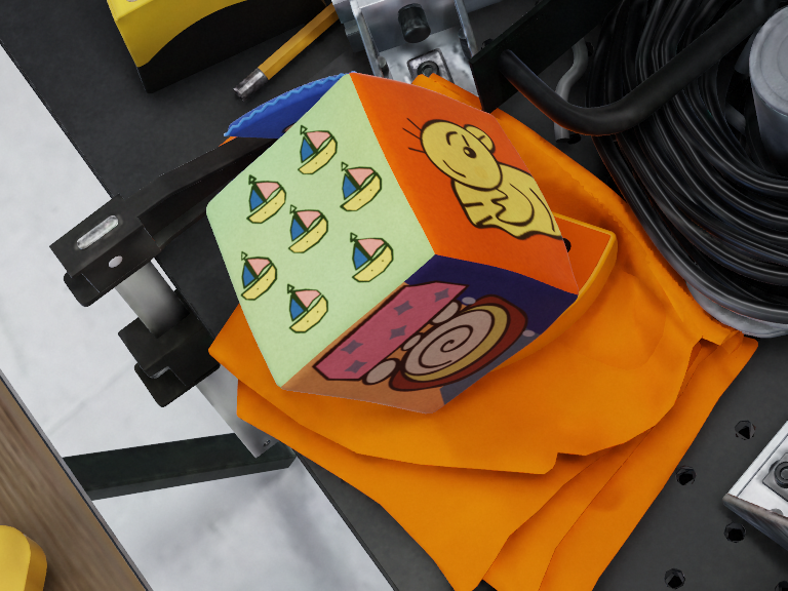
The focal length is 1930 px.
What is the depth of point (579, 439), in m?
0.652
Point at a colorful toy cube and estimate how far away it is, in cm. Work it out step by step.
Location: (406, 298)
Opposite edges: (312, 82), (458, 393)
Span in the image = √((458 − 312)² + (393 − 82)²) = 344 px
Physical span ≈ 11.7 cm
Distance from the camera = focal length × physical span ÷ span in the image = 1930 × 11.7 ÷ 344 = 65.6 cm
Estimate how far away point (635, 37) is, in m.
0.689
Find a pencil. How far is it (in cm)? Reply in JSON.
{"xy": [268, 68], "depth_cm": 76.7}
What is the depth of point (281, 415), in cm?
71.3
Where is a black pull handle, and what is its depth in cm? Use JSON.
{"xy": [523, 42], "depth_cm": 68.5}
